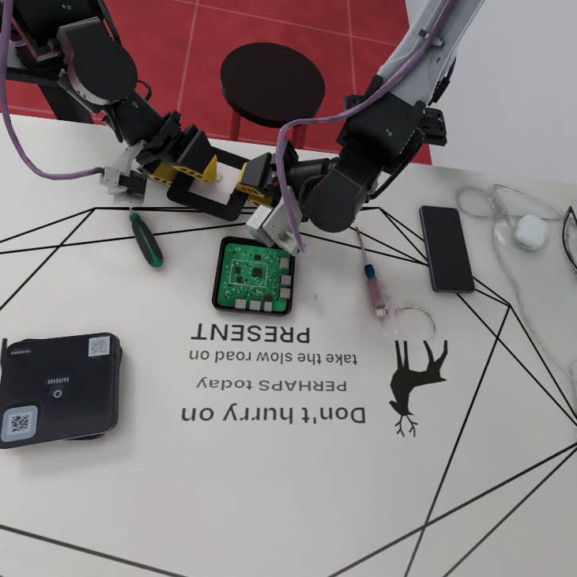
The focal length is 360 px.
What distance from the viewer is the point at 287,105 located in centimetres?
104.1

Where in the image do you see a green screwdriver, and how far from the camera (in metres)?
(138, 229), 0.513 metres

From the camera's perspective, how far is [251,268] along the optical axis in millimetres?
532

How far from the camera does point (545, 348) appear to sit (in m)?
0.556

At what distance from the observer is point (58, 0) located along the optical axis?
1.219ft

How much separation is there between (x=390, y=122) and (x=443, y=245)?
0.951 ft

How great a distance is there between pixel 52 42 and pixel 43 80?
11.42 inches

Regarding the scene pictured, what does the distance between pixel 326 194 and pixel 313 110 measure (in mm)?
805

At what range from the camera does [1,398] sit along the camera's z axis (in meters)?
0.409

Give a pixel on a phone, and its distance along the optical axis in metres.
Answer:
(442, 234), 0.603 metres

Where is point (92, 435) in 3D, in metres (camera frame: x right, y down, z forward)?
(-0.216, 0.160, 0.429)

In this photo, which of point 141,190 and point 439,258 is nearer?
point 141,190

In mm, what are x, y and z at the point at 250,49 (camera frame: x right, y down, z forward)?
(-116, -750, 1092)

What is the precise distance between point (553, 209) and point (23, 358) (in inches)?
34.58

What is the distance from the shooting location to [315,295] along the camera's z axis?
539 millimetres

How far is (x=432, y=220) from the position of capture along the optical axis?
610 millimetres

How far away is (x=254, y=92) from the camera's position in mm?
1037

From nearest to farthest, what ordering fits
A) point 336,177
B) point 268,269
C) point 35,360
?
point 336,177 → point 35,360 → point 268,269

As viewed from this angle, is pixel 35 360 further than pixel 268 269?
No
